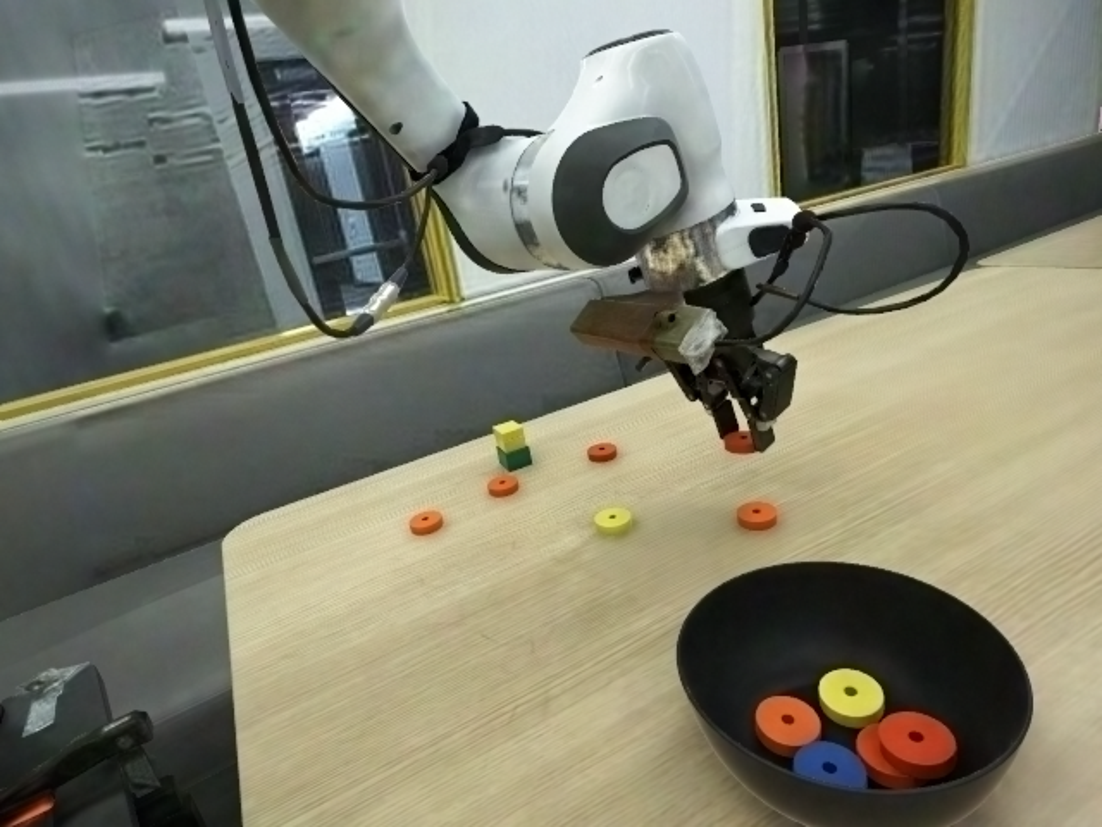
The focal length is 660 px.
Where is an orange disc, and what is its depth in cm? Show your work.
Location: (791, 717)
Endpoints: (756, 727), (821, 727)
Apparent size = 821 - 756 = 65 px
Physical size ≈ 3.6 cm
Distance = focal length · physical size / apparent size = 660 · 3.6 / 65 = 36.6 cm
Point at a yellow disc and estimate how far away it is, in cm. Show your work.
Location: (861, 700)
Endpoints: (851, 670), (851, 726)
Apparent size = 726 - 670 = 56 px
Physical size ≈ 3.4 cm
Distance = focal length · physical size / apparent size = 660 · 3.4 / 56 = 40.1 cm
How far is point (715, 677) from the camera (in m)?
0.41
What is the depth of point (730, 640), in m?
0.43
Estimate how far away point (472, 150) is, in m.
0.49
